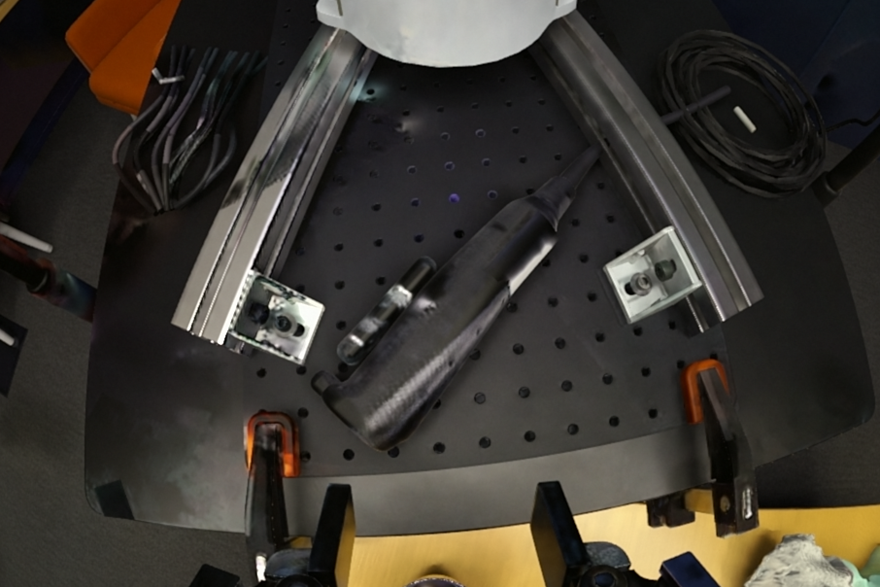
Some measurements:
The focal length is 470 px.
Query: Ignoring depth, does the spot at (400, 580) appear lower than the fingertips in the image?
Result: yes
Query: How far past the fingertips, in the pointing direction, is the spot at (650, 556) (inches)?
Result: around 6.1 inches
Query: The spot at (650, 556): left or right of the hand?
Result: right
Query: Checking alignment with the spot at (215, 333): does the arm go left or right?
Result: left
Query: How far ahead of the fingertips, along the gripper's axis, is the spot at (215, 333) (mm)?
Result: around 104 millimetres
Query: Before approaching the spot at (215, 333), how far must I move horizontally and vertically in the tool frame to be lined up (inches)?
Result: left: 4.6 inches and up: 0.4 inches
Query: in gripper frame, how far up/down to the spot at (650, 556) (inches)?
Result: down: 10.2 inches
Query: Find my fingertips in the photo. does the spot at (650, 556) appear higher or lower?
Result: lower
